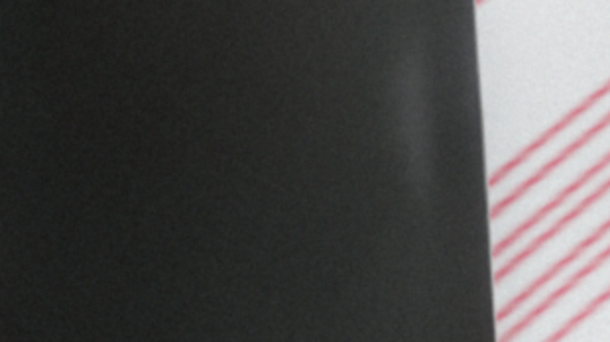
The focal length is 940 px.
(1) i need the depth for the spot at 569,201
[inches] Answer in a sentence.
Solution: I'd estimate 6.4 in.
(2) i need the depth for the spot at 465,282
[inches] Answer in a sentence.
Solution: I'd estimate 5.3 in.
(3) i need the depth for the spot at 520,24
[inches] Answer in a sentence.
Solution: I'd estimate 6.6 in.
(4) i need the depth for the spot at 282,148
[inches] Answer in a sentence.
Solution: I'd estimate 5.3 in.
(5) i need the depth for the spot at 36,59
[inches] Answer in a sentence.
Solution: I'd estimate 5.1 in.
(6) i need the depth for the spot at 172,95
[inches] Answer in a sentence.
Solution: I'd estimate 5.2 in.
